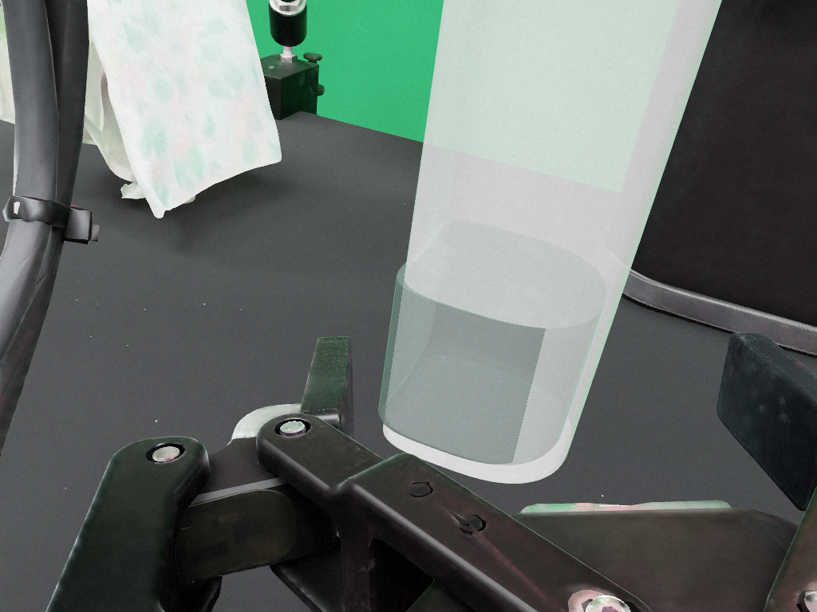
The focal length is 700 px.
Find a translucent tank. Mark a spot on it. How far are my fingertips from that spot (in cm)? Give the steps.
Where the fingertips would meet: pixel (527, 349), depth ≈ 17.3 cm
Translucent tank: pixel (504, 356), depth ≈ 24.3 cm
Forward = object depth − fingertip depth = 24.3 − 17.3 = 7.0 cm
Right of the fingertips ≈ 0.4 cm
Down from the fingertips ≈ 0.7 cm
Straight-line distance = √(forward² + right² + down²) = √(7.0² + 0.4² + 0.7²) = 7.0 cm
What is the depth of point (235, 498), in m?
0.107
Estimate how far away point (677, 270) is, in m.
0.397
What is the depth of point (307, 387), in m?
0.131
